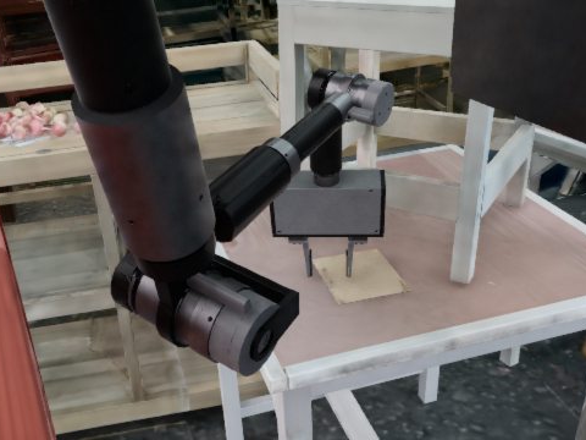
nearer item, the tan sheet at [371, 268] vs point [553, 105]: point [553, 105]
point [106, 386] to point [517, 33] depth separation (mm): 1247
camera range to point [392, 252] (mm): 1039
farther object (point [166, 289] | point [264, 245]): point [264, 245]
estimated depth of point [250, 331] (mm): 466
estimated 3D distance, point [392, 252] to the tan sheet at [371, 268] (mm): 63
